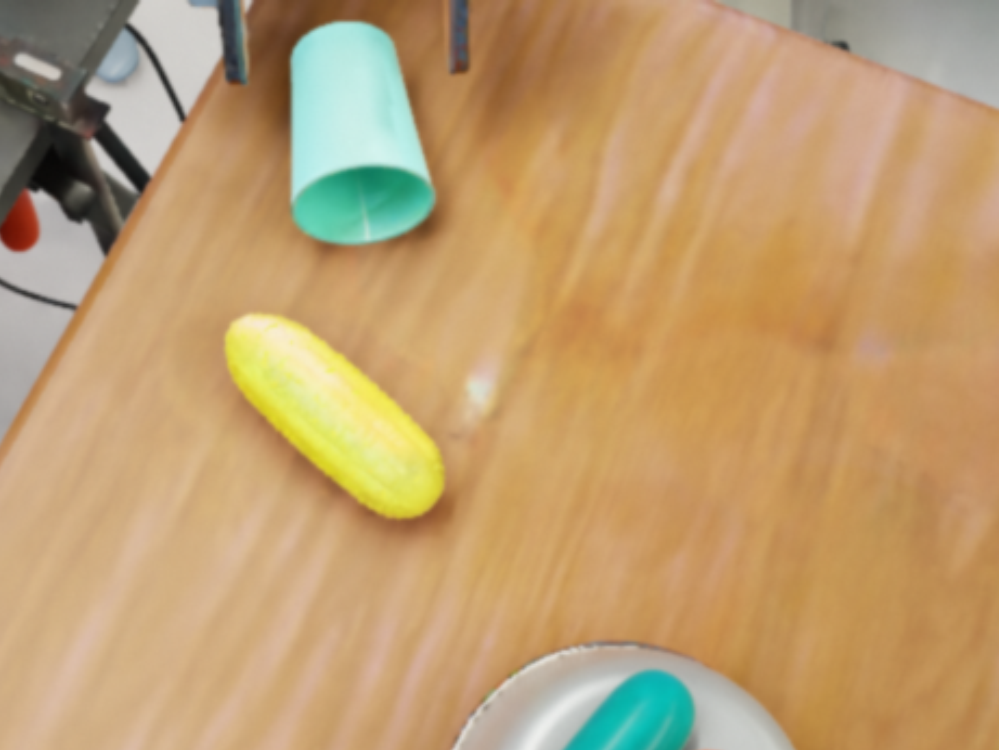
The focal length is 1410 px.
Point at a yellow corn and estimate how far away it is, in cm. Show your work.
Location: (336, 399)
Edge pixels: (232, 323), (433, 503)
Size in pixels = √((433 - 232)² + (503 - 323)²) = 270 px
Actual size ≈ 9.0 cm
Depth = focal length × actual size / size in pixels = 1410 × 9.0 / 270 = 47.0 cm
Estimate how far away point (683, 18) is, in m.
0.546
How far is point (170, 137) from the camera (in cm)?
138.8
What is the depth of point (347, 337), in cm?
49.8
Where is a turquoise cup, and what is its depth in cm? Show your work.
Location: (352, 161)
Edge pixels: (362, 24), (362, 244)
Size in pixels = 244 - 24 = 220 px
Actual size ≈ 7.7 cm
Depth = focal length × actual size / size in pixels = 1410 × 7.7 / 220 = 49.4 cm
